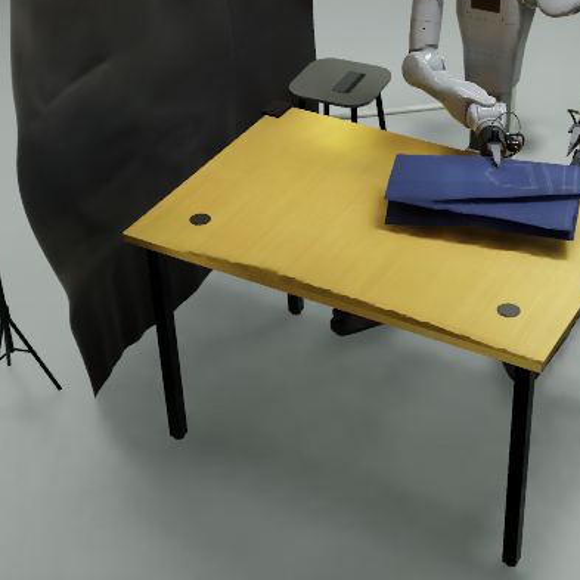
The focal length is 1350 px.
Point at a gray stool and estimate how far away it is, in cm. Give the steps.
Location: (344, 84)
Opposite edges: (296, 76), (382, 98)
Span in pixels = √((382 − 296)² + (98 − 76)²) = 89 px
Physical span ≈ 30.2 cm
Depth = focal length × physical span / span in pixels = 1350 × 30.2 / 89 = 458.1 cm
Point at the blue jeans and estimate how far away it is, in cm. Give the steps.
Location: (468, 195)
Opposite edges: (386, 185), (579, 203)
Span in pixels = √((579 − 386)² + (203 − 185)²) = 194 px
Physical span ≈ 50.8 cm
Depth = focal length × physical span / span in pixels = 1350 × 50.8 / 194 = 353.5 cm
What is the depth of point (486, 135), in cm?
366.3
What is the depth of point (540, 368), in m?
3.126
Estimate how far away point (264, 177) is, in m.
3.814
